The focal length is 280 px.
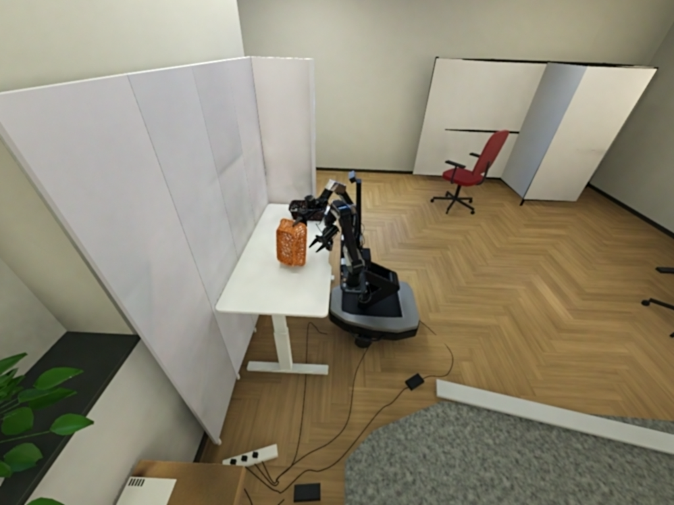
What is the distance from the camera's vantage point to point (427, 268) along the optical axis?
9.678 feet

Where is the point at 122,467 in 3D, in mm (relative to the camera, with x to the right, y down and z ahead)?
(-774, 777, 994)

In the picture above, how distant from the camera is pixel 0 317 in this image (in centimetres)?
82.2

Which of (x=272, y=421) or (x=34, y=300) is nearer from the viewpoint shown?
(x=34, y=300)

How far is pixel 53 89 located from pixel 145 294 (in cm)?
60.4

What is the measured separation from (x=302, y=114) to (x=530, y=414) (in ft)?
8.357

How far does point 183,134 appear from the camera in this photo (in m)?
1.132

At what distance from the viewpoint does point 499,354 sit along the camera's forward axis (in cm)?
214.9

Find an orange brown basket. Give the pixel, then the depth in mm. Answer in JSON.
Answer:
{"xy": [282, 228], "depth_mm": 1604}

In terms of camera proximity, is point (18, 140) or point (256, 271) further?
point (256, 271)

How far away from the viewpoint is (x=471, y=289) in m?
2.715

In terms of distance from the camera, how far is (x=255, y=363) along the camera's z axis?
6.569 ft

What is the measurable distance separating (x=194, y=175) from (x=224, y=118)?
1.501ft

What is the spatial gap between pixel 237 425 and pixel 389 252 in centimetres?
218.1

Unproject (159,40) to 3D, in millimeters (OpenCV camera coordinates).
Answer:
(-700, -838, 1090)

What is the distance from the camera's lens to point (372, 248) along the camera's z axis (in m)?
3.213

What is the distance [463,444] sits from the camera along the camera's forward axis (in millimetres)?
1657
